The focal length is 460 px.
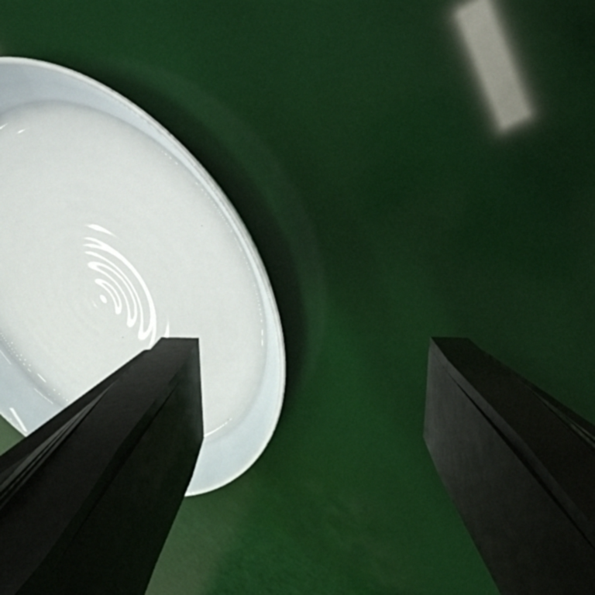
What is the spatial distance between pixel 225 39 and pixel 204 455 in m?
0.160

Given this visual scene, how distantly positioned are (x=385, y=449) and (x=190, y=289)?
96 millimetres

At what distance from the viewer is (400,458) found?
17.7cm

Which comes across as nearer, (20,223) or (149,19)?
(149,19)

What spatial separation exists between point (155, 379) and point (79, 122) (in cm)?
12.9

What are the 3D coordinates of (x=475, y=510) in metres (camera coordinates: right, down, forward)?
(0.025, 0.030, 0.066)

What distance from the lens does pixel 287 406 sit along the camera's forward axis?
18.7 centimetres

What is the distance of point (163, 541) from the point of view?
0.066m

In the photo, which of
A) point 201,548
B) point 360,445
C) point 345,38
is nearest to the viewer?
point 345,38

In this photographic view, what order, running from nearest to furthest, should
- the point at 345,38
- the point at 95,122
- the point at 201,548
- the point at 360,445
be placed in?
the point at 345,38 → the point at 95,122 → the point at 360,445 → the point at 201,548

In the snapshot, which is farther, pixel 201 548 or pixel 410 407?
pixel 201 548

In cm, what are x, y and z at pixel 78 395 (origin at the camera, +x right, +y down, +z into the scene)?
(-10.8, 4.8, 22.9)

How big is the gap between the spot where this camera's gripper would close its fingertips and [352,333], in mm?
67

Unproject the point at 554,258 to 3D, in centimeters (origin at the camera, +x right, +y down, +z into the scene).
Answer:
(7.1, -1.1, 12.8)

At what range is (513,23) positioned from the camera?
110 millimetres

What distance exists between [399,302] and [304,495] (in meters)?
0.106

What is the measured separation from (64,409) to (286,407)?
129 mm

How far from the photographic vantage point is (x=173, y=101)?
14.9 cm

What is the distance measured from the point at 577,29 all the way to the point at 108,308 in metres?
0.180

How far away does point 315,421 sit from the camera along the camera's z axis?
18.5cm

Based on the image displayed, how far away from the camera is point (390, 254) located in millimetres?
144

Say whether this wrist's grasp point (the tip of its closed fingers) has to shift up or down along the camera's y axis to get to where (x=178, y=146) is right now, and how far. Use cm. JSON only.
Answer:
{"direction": "up", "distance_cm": 5.9}

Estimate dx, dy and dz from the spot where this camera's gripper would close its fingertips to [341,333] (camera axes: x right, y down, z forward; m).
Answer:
(0.012, -0.004, 0.067)

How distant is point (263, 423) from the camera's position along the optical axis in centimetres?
17.3

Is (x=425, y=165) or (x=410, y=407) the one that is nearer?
(x=425, y=165)

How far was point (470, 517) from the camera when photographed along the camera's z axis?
68 millimetres

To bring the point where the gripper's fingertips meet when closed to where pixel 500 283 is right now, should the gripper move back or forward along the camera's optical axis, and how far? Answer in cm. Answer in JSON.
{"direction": "forward", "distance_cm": 4.0}
